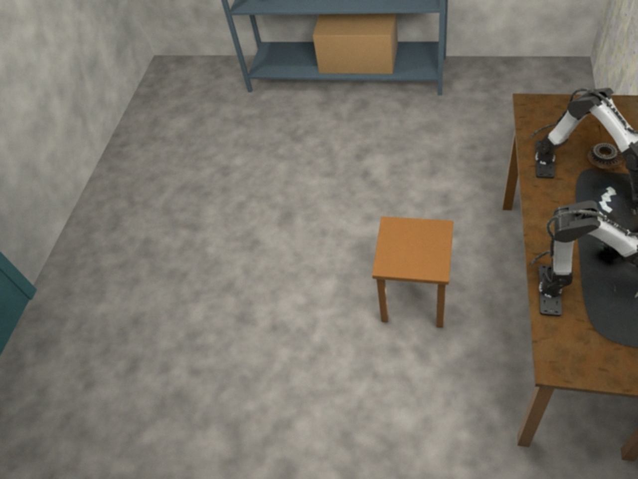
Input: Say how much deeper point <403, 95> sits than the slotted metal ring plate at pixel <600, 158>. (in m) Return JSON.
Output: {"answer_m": 1.48}
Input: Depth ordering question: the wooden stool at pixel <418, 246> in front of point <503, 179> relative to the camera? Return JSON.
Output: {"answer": true}
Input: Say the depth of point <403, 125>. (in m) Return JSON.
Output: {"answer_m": 3.71}
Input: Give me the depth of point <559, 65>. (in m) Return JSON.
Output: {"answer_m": 3.84}
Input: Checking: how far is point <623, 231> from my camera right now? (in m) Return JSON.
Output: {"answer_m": 1.79}
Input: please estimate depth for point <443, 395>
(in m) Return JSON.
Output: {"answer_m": 2.69}
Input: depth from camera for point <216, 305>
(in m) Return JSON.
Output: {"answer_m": 3.13}
